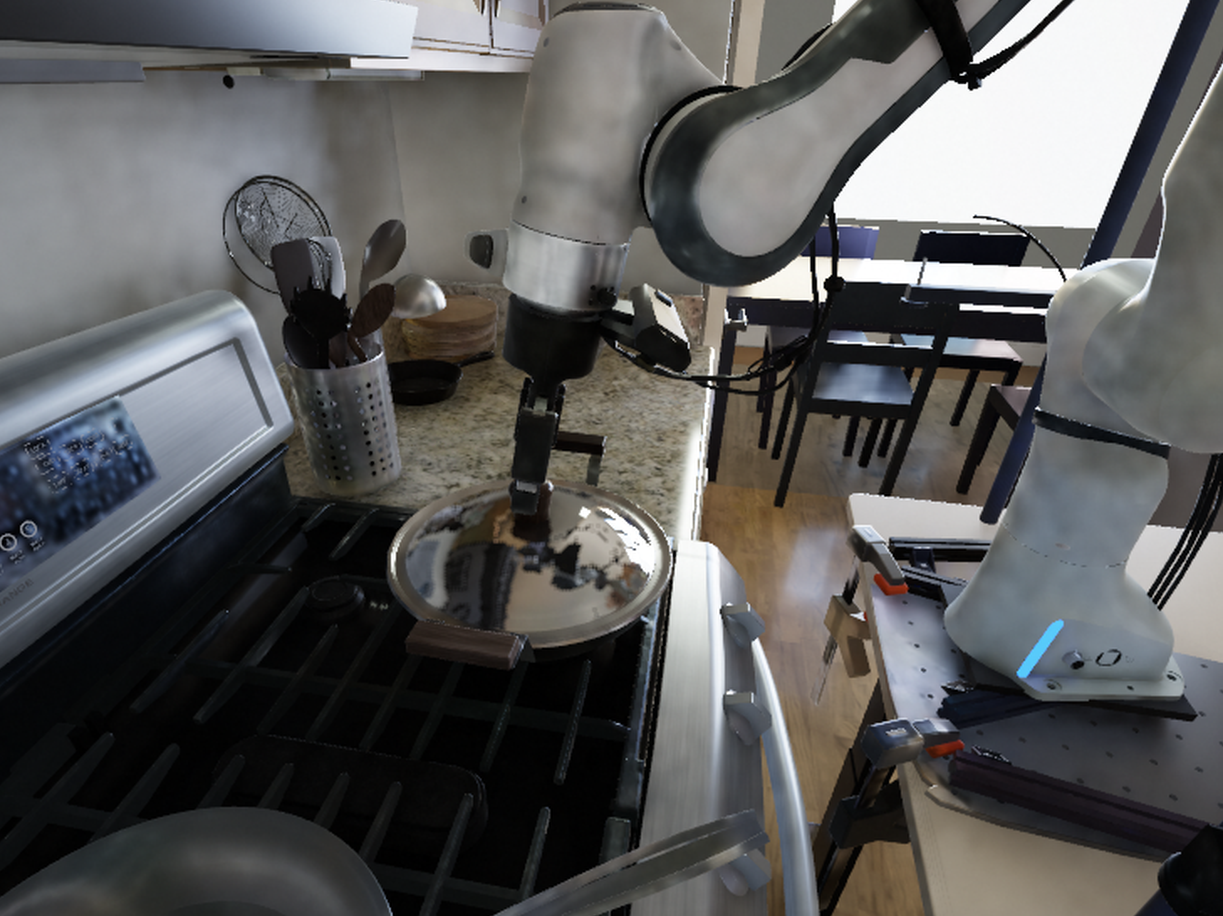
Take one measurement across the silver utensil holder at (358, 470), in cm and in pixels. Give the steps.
Real span: about 11.5 cm
Opposite edges: (302, 428), (392, 411)
Apparent span = sqrt((392 - 302)^2 + (428 - 411)^2) = 92 px
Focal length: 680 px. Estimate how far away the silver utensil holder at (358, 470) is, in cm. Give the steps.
Depth = focal length * real span / apparent span = 680 * 11.5 / 92 = 85.0 cm
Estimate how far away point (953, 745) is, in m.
0.661
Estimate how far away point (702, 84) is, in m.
0.432
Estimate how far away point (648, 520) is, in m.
0.690
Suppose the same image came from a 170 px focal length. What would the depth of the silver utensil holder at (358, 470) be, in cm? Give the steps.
Depth = focal length * real span / apparent span = 170 * 11.5 / 92 = 21.2 cm
